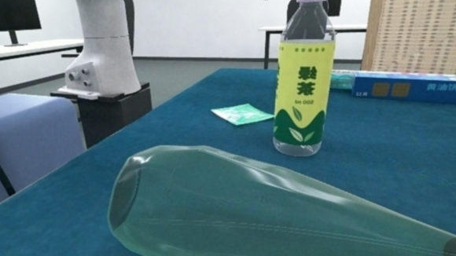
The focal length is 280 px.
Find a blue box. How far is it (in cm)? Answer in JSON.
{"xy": [454, 89], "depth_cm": 55.3}
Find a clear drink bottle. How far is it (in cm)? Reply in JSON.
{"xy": [299, 133], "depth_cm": 36.3}
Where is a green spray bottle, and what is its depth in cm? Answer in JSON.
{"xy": [248, 232], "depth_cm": 16.7}
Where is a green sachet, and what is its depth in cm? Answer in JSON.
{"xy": [243, 113], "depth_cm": 54.5}
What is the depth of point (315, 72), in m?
0.333
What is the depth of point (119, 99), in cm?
69.4
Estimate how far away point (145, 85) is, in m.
0.795
